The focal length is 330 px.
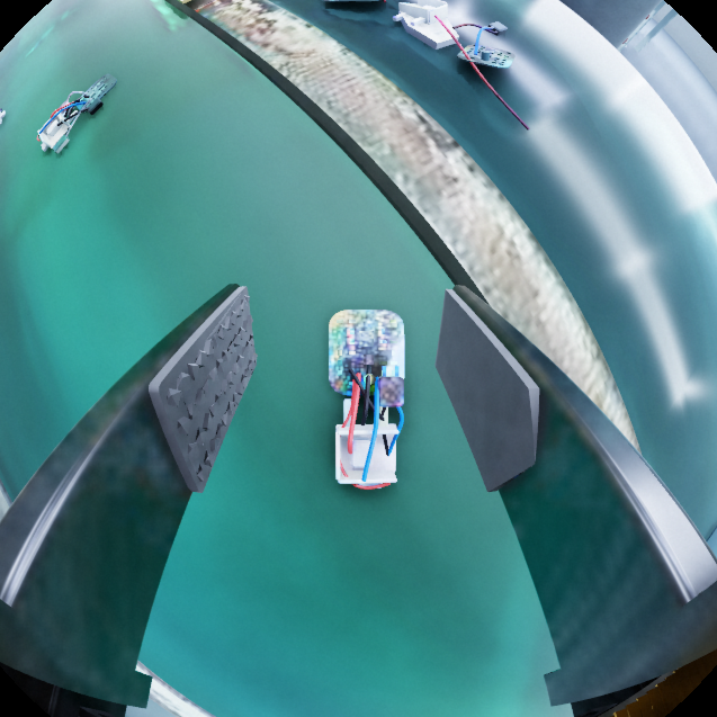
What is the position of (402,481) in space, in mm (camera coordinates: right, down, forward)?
(23, 64, 161)

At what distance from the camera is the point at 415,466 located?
162 millimetres

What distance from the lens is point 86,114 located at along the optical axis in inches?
5.88

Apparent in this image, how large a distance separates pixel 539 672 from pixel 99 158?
57.4cm

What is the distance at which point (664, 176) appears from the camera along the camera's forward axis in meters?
0.163

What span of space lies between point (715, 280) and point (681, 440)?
6.30 inches

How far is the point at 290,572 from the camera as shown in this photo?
0.159 m

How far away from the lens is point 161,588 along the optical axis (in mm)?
156

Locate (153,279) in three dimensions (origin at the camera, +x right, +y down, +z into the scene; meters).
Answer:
(-0.116, -0.045, 0.155)

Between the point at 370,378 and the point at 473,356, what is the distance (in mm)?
88

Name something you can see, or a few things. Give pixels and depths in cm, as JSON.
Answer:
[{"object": "circuit board assembly", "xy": [375, 353], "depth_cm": 15.8}, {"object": "circuit board assemblies", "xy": [430, 26], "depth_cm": 14.7}]

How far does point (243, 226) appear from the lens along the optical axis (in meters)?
0.157

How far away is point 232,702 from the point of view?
15.8cm

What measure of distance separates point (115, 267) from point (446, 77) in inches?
9.69

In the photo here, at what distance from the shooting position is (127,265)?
154mm
